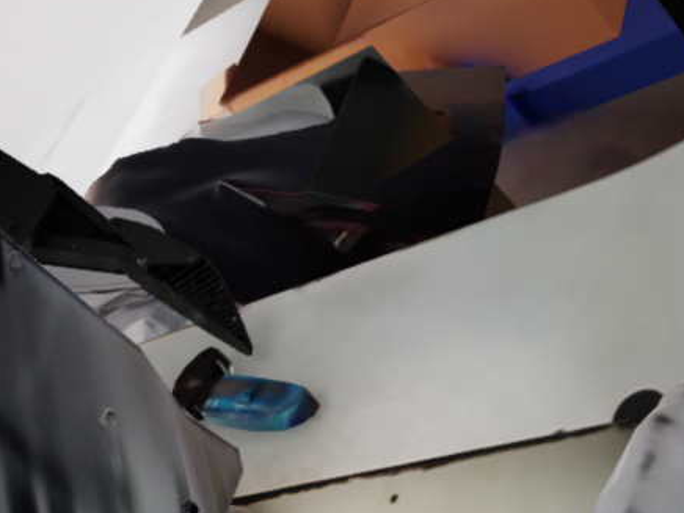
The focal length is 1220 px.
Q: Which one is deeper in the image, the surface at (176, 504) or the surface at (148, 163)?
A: The farther one is the surface at (148, 163).
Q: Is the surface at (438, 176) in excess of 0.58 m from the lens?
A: Yes
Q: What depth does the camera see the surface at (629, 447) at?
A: 0.30 m, roughly.
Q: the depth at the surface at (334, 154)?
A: About 1.35 m.
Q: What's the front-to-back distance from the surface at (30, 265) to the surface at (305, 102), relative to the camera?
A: About 1.20 m.
